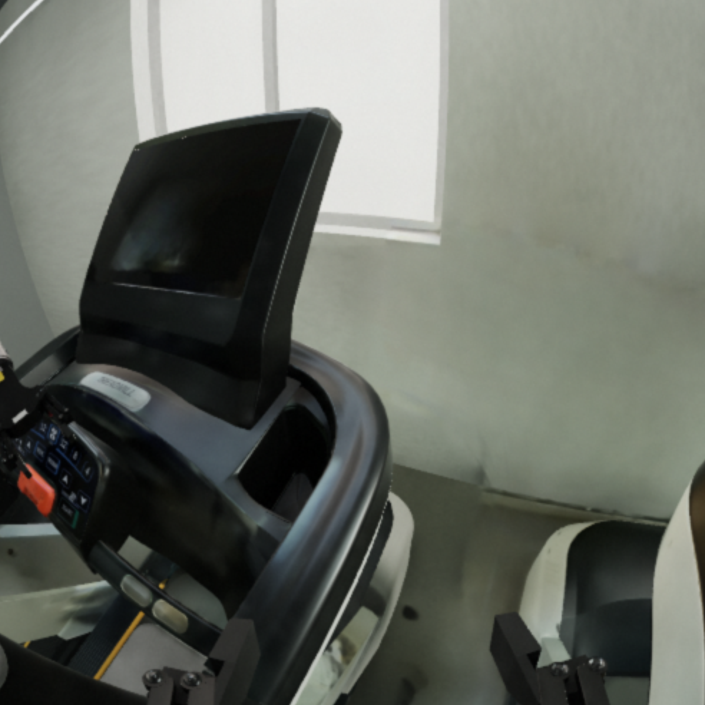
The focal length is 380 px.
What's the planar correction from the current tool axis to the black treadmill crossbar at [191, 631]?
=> The end effector points straight at the black treadmill crossbar after shifting 199 millimetres to the left and 222 millimetres down.
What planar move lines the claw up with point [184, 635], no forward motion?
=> The planar move that aligns the end effector with point [184, 635] is 208 millimetres to the left and 228 millimetres down.
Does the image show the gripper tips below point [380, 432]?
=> Yes.
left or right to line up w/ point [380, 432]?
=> For alignment with point [380, 432], the direction of travel is right.
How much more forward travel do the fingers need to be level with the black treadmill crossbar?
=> Looking down the gripper's axis, the fingertips are behind the black treadmill crossbar by 235 millimetres.
